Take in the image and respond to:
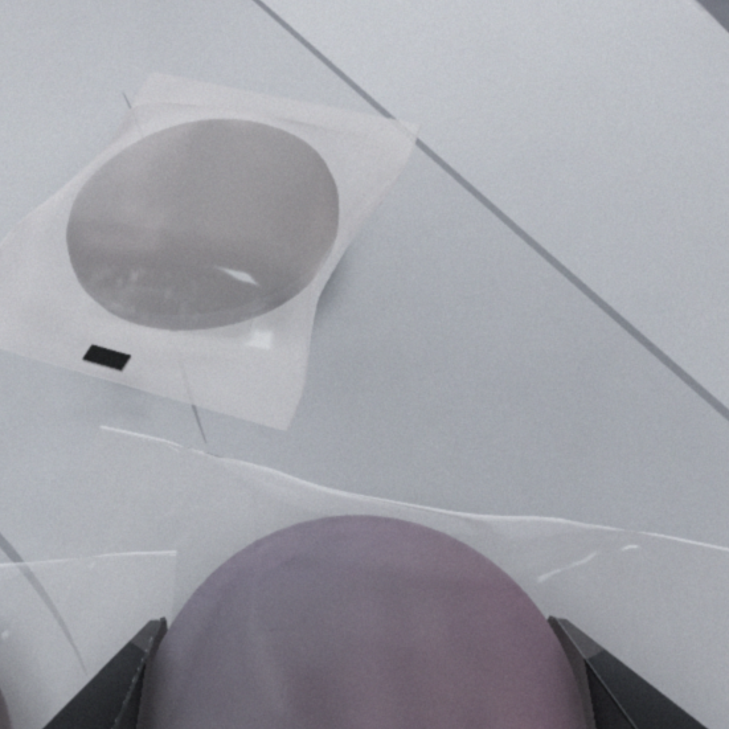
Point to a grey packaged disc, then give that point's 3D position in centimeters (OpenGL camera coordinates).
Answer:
(152,306), at (-3.4, 0.9, -13.8)

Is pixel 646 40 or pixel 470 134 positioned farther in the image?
pixel 646 40

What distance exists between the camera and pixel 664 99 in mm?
210

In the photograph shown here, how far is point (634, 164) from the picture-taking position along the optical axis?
0.194m

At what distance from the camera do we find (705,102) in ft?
0.690

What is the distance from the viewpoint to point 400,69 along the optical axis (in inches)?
8.47

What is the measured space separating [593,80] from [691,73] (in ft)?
0.082

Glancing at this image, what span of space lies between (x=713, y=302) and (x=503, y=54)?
0.090 m

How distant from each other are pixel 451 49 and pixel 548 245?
74mm

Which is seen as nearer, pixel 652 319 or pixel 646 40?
pixel 652 319

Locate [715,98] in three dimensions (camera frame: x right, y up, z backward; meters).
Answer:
(0.084, 0.064, -0.211)

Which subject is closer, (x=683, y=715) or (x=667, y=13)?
(x=683, y=715)

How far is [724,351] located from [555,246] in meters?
0.037

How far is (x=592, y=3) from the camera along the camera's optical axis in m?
0.239

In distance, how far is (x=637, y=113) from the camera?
207mm

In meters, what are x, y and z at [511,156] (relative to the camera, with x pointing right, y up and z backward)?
(0.033, 0.046, -0.194)

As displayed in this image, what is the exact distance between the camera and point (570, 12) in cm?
23.5

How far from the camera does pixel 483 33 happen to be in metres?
0.227
